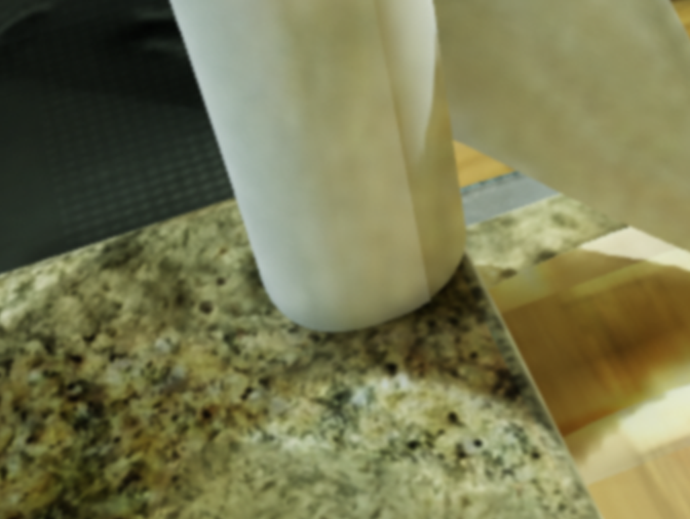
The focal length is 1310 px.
### How far back from the lens is the spot at pixel (96, 482)?
735 mm

### How much extra depth does the spot at pixel (607, 389) have over the spot at pixel (498, 496)?
135 mm

### Estimate the camera's range to the spot at pixel (361, 320).
768 mm

